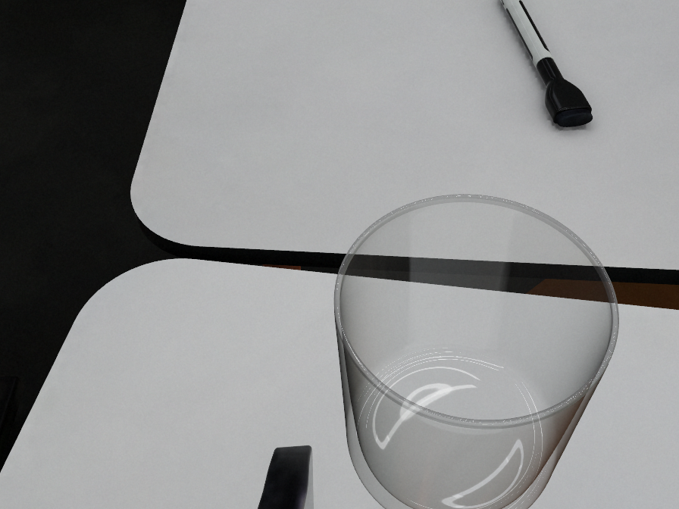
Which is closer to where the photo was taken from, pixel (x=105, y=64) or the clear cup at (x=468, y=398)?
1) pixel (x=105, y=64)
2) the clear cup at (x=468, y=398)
2) the clear cup at (x=468, y=398)

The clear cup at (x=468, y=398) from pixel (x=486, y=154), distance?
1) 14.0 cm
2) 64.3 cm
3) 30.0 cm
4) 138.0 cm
1) 14.0 cm

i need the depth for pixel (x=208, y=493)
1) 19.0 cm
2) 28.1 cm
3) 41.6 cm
2) 28.1 cm

